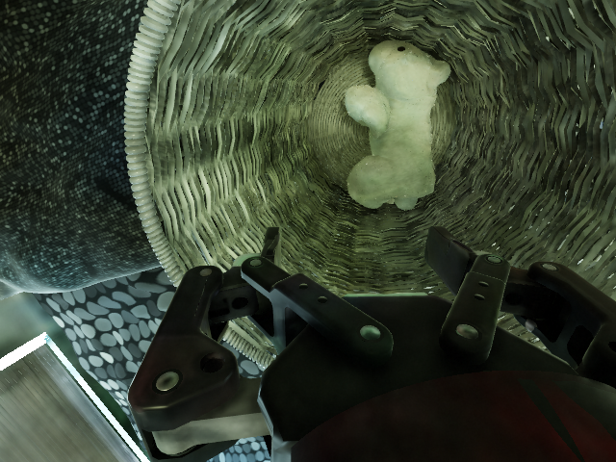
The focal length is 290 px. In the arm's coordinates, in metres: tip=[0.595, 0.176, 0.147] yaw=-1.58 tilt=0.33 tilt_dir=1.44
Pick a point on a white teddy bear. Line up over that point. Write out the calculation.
White teddy bear: at (410, 135)
Spot straight below the gripper: (374, 179)
Error right in the image ≈ 0.032 m
Error up in the image ≈ 0.045 m
Image right, in the arm's axes = (cos(yaw), sin(yaw)) = (cos(-1.58), sin(-1.58)) = (-0.009, -1.000)
Image up, in the arm's axes = (-sin(yaw), cos(yaw)) = (1.000, -0.009)
Move = error right × image right + error up × image up = 0.032 × (-0.009, -1.000) + 0.045 × (1.000, -0.009) = (0.045, -0.032) m
Goal = tip + move = (0.595, 0.176) + (0.045, -0.032) = (0.640, 0.144) m
Distance to move = √(0.045² + (-0.032)²) = 0.055 m
Lined up before moving (within 0.02 m)? 0.055 ≥ 0.02, so no
